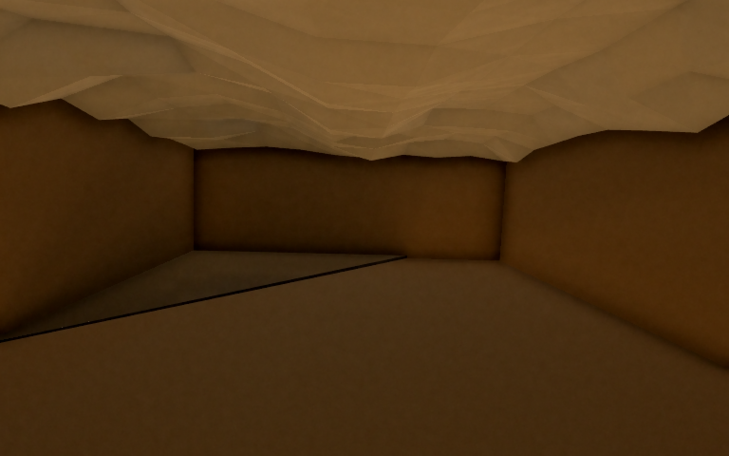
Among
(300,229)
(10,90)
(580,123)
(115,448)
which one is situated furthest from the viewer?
(300,229)

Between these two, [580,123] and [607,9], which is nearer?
[607,9]

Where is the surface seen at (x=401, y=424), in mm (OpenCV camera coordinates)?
(8, 41, 97)

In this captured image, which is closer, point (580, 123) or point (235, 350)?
point (235, 350)

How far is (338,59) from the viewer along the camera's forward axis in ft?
0.329

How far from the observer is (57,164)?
16.6 centimetres

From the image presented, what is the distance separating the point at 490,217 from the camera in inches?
12.89

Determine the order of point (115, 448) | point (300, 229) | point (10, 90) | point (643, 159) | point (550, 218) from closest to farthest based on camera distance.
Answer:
1. point (115, 448)
2. point (10, 90)
3. point (643, 159)
4. point (550, 218)
5. point (300, 229)

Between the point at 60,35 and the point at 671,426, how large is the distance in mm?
172

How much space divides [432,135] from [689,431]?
19.6 cm

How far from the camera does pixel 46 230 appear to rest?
16.1 cm

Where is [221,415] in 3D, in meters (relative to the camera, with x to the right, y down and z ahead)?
(-0.030, 0.040, 0.098)

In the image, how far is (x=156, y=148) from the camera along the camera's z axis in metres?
0.253

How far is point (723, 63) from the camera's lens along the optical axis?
107mm

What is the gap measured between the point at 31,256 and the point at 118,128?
0.078 meters

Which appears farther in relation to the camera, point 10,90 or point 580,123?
point 580,123

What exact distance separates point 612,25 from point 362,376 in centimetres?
10.0

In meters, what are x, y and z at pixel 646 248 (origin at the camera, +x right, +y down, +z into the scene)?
(0.105, 0.008, 0.172)

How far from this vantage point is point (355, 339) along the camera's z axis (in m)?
0.149

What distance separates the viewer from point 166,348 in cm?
13.7

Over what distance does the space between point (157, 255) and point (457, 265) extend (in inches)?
7.22

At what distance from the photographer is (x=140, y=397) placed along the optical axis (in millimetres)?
105

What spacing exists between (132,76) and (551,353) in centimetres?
16.9
